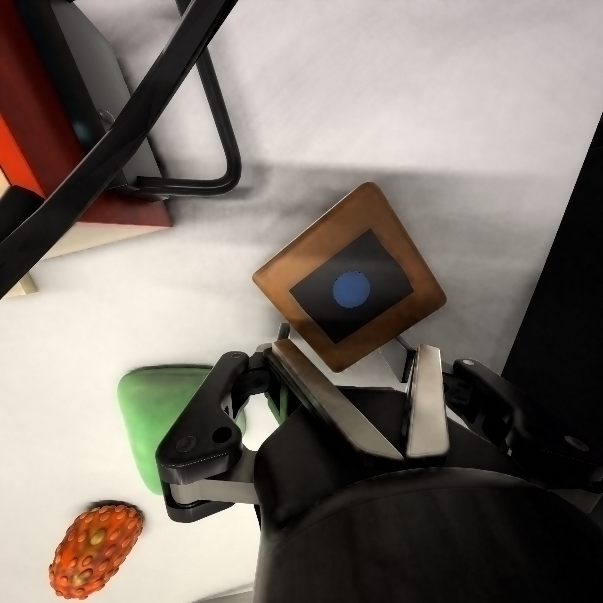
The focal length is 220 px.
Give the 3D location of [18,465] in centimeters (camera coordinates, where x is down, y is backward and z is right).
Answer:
(17.2, -23.5, -29.8)

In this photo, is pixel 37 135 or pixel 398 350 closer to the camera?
pixel 37 135

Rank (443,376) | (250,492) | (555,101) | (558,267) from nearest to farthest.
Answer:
(250,492) < (443,376) < (555,101) < (558,267)

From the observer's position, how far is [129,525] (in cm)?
24.1

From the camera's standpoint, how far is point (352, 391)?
0.095 meters

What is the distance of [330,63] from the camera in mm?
132

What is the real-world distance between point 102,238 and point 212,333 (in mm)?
95

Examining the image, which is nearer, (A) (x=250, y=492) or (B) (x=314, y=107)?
(A) (x=250, y=492)

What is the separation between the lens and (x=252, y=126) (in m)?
0.141

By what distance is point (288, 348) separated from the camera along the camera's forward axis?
106mm

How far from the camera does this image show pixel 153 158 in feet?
0.432

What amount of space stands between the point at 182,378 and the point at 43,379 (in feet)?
0.463

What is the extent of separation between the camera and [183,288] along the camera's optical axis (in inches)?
6.88

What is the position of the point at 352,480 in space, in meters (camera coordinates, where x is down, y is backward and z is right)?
(0.049, -0.061, 0.014)

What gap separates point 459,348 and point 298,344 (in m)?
0.137

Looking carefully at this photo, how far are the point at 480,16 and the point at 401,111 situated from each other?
5.8cm

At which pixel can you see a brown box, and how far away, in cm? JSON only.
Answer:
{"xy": [352, 271], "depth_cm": 12.8}

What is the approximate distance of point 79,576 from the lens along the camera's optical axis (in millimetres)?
207
